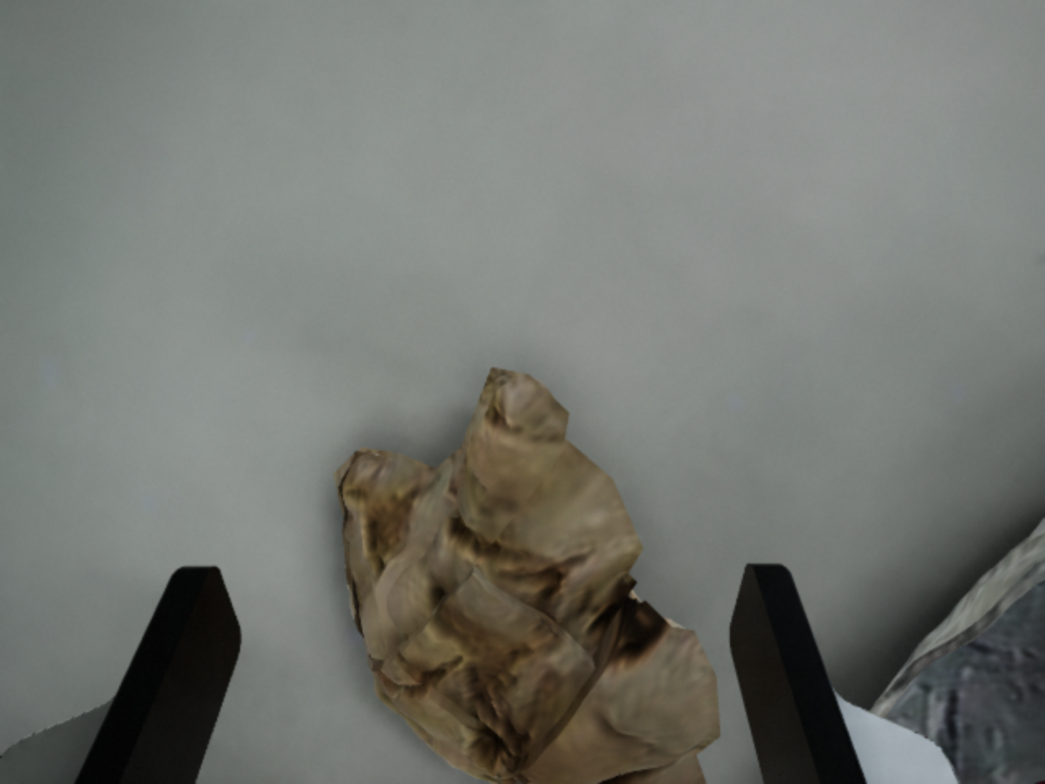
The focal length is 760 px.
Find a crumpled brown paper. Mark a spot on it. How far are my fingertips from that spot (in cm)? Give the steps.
Where the fingertips would meet: at (486, 541), depth: about 14.0 cm
Crumpled brown paper: at (546, 588), depth: about 17.7 cm
Forward = object depth - fingertip depth = 17.7 - 14.0 = 3.7 cm
Right of the fingertips: about 1.2 cm
Down from the fingertips: about 1.8 cm
Total distance = sqrt(forward^2 + right^2 + down^2) = sqrt(3.7^2 + 1.2^2 + 1.8^2) = 4.3 cm
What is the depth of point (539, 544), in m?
0.172
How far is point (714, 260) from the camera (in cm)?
21.0
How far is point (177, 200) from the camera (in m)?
0.208
